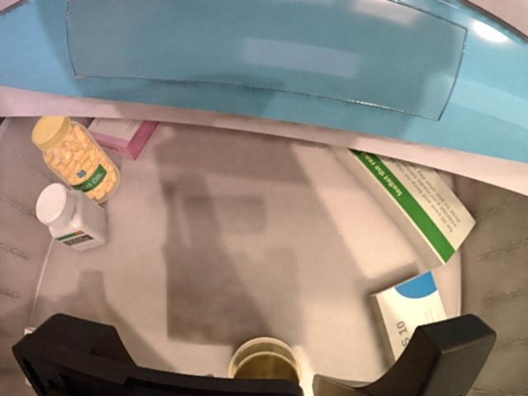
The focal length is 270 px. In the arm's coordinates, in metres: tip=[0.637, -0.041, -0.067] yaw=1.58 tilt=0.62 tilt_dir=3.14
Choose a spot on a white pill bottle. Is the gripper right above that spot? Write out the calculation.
White pill bottle: pixel (73, 233)
Going straight down, the gripper lands at: (263, 374)
Error right in the picture: about -0.147 m
Error up in the picture: about 0.086 m
Picture right, in the arm's axes = (cos(yaw), sin(yaw)) = (cos(1.58), sin(1.58)) = (-0.009, 1.000)
Picture up, in the arm's axes = (-sin(yaw), cos(yaw)) = (-1.000, -0.009)
Move = error right * picture right + error up * picture up = -0.147 * (-0.009, 1.000) + 0.086 * (-1.000, -0.009) = (-0.085, -0.148) m
Target = tip + move = (0.637, -0.041) + (-0.085, -0.148) = (0.552, -0.189) m
Length of the move = sqrt((-0.085)^2 + (-0.148)^2) = 0.171 m
Lined up (within 0.02 m)? 0.171 >= 0.02, so no
